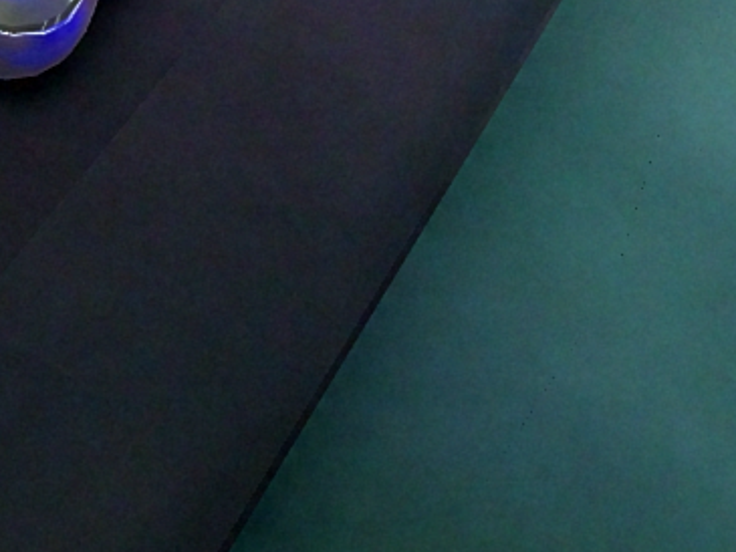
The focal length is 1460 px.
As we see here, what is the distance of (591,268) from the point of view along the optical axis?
0.674ft

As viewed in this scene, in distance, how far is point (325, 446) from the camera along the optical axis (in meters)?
0.177

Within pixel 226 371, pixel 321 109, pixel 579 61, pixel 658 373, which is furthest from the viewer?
pixel 579 61

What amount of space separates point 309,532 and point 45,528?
0.047 m

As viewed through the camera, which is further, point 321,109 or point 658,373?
point 658,373

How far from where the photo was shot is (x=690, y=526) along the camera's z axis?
0.189 metres

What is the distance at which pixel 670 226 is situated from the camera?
0.703 feet

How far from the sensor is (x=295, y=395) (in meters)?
0.146

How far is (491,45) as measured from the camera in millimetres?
180

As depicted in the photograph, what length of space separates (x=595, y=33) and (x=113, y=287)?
0.362 ft

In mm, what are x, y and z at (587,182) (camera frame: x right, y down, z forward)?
(32, -14, 213)

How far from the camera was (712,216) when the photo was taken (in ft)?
0.715

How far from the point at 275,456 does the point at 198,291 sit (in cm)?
1.9

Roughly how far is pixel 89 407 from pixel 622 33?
0.409 ft

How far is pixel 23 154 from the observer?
0.542 feet

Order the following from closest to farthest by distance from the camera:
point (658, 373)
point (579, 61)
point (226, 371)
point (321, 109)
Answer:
point (226, 371)
point (321, 109)
point (658, 373)
point (579, 61)

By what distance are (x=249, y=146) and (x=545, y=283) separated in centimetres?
5.8

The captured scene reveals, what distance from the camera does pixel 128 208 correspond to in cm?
15.1

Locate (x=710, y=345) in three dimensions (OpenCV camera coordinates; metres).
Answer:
(0.048, 0.010, 0.206)

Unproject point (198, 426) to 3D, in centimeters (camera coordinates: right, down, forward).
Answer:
(-1.7, 1.5, 14.1)

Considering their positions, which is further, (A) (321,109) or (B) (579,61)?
(B) (579,61)

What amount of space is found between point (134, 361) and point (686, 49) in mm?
126

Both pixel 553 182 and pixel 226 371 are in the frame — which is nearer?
pixel 226 371
